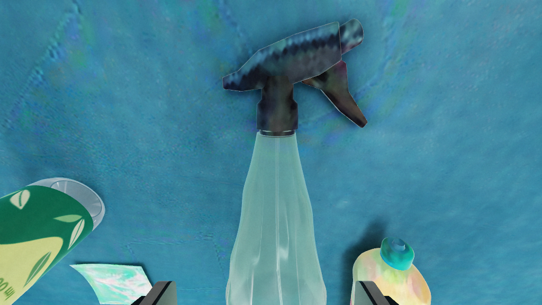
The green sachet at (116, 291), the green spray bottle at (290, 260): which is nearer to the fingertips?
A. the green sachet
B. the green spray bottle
B. the green spray bottle

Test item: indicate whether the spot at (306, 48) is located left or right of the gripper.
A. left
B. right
B. right

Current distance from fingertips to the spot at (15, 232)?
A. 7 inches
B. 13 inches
A. 7 inches

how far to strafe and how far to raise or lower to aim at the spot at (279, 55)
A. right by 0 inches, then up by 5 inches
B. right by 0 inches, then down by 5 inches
A. right by 0 inches, then up by 5 inches

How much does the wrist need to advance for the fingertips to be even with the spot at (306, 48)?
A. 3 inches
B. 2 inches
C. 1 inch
C. 1 inch

